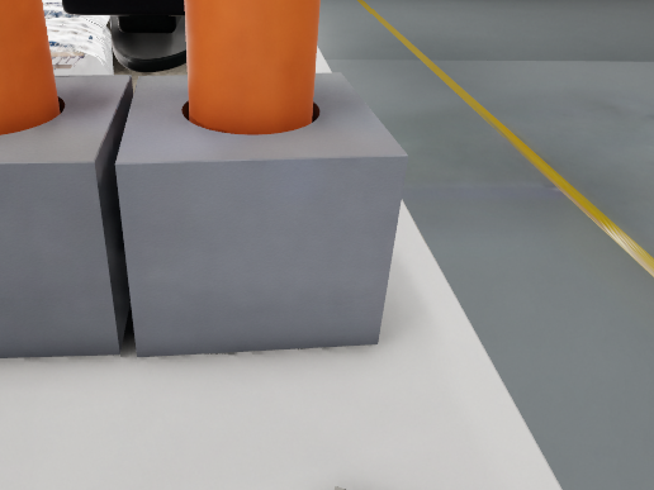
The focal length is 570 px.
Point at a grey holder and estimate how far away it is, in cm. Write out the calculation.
Pixel: (294, 258)
Edge pixels: (121, 217), (400, 207)
Size in pixels = √((400 − 121)² + (217 − 207)²) = 279 px
Real size ≈ 8.8 cm
Depth = focal length × real size / size in pixels = 570 × 8.8 / 279 = 18.0 cm
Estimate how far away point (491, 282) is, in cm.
140.0
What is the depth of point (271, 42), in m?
0.175
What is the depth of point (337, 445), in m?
0.174
